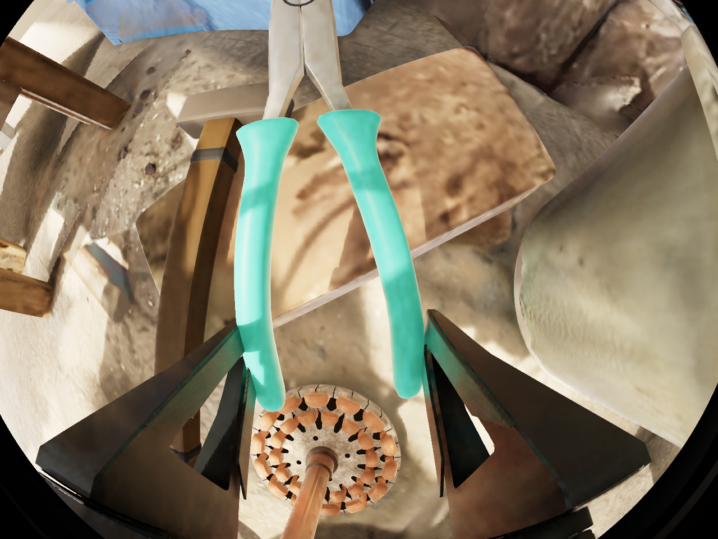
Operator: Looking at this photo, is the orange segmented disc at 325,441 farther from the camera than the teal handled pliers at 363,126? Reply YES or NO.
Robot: YES
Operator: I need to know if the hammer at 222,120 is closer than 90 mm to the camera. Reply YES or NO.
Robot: NO
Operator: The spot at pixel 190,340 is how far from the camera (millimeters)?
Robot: 137 mm or so.
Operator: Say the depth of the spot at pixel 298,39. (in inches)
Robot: It's 2.7 in away.
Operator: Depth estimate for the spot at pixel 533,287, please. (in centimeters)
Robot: Depth: 18.3 cm.
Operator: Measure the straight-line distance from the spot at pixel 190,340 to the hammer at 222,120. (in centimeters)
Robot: My estimate is 13.1 cm.
